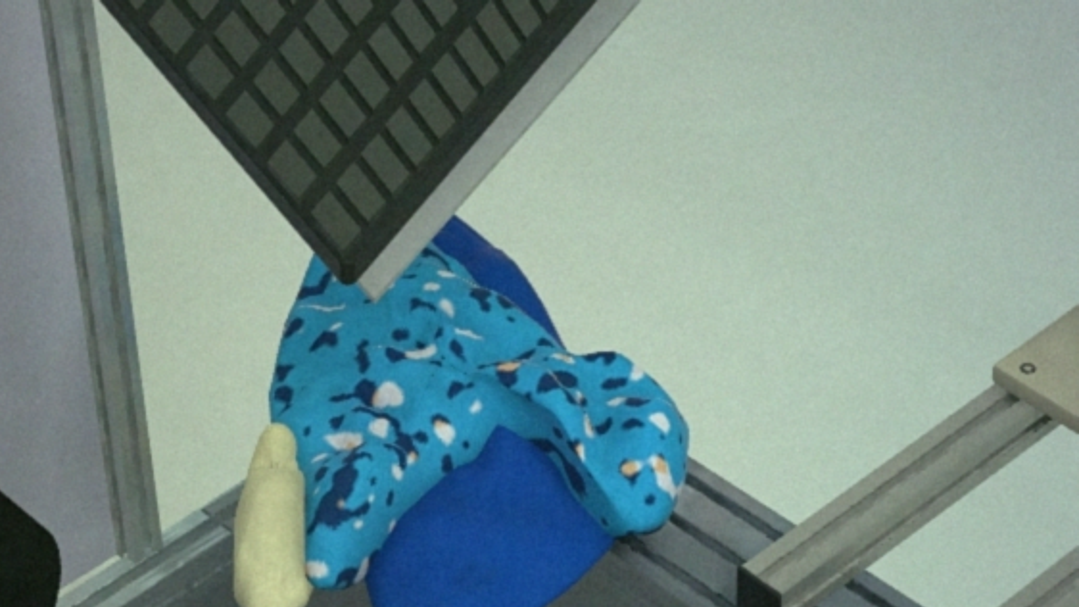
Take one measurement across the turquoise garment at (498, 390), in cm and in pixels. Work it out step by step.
Real span ≈ 19.5 cm
Edge pixels: (290, 428), (636, 366)
Span in pixels = √((636 - 290)² + (428 - 366)²) = 352 px
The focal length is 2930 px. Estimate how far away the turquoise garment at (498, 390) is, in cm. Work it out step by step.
Depth = focal length × real span / span in pixels = 2930 × 19.5 / 352 = 162.3 cm
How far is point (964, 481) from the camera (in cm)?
160.7
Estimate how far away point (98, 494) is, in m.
1.566
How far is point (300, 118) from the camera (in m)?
1.331
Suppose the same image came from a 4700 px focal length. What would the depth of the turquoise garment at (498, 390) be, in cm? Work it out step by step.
Depth = focal length × real span / span in pixels = 4700 × 19.5 / 352 = 260.4 cm
